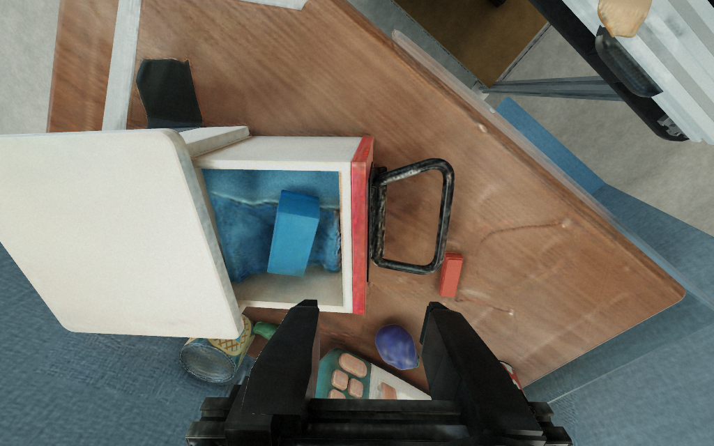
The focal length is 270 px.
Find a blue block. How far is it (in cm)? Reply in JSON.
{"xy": [303, 217], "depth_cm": 18.0}
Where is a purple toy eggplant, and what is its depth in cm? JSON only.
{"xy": [394, 344], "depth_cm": 28.4}
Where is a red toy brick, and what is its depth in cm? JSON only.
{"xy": [451, 258], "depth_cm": 25.9}
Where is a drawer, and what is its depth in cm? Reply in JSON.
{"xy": [355, 214], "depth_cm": 16.6}
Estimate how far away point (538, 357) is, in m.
0.319
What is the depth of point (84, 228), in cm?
16.9
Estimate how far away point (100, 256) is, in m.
0.178
